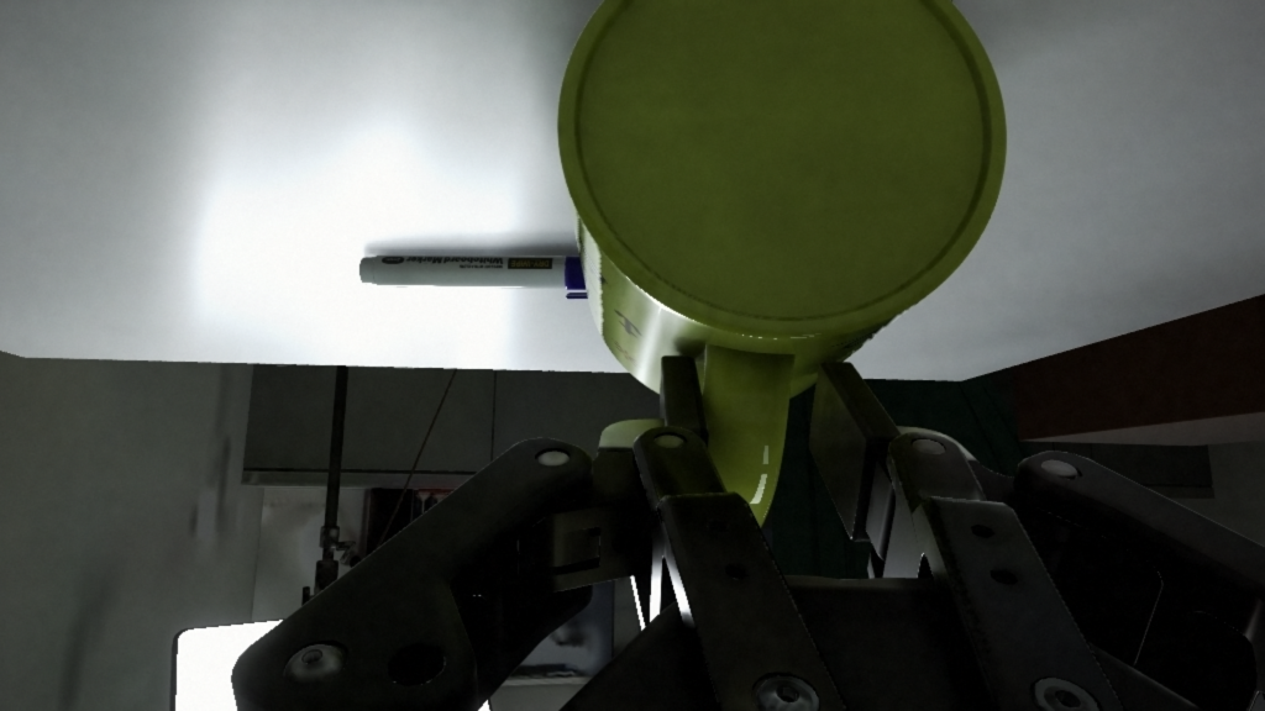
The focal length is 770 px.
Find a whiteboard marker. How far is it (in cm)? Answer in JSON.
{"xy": [539, 269], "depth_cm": 34.6}
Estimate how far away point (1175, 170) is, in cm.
26.3
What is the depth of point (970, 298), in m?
0.426
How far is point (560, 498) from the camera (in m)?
0.112
